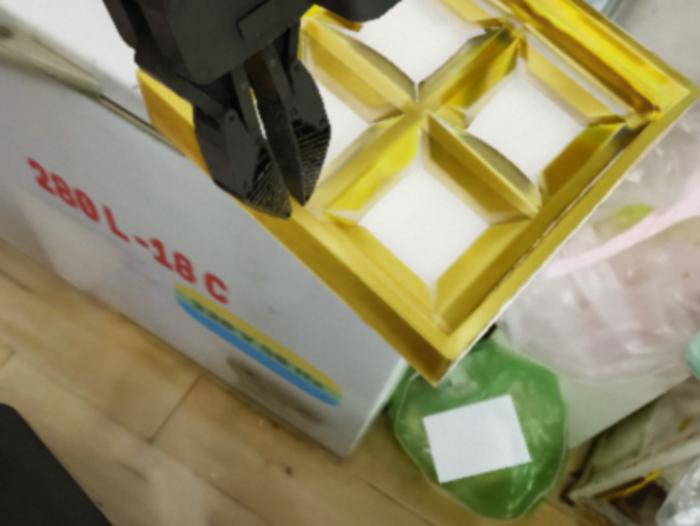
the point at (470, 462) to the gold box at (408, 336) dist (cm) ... 73.9
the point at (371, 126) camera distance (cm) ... 54.7
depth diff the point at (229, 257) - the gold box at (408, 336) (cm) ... 41.4
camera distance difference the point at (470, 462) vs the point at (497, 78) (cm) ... 57.2
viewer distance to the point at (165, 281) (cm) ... 107.6
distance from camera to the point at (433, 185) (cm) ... 53.7
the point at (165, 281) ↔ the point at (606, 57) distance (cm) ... 70.8
